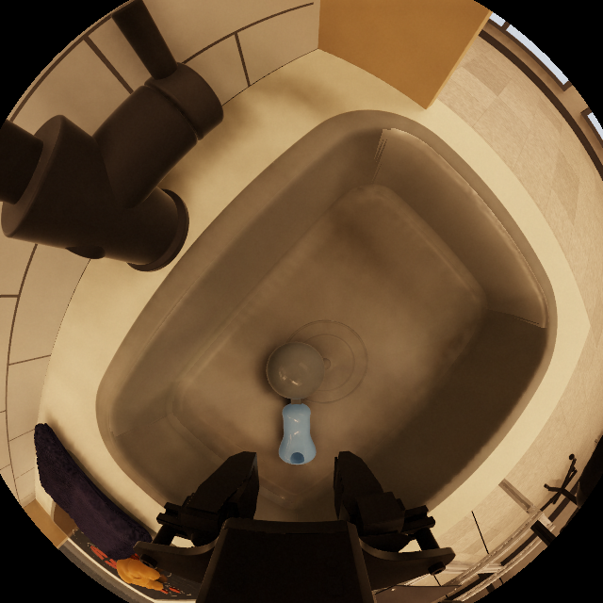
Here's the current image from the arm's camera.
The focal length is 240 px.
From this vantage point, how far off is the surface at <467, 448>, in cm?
9.0cm or so.
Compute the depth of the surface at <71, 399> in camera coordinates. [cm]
About 8.8cm.
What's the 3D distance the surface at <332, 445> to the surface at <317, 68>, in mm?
I get 238mm.
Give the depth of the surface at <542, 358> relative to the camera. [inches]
Depth: 3.2in.
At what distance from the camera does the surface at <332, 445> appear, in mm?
It's roughly 150mm from the lens.
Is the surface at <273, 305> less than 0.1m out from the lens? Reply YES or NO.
NO.
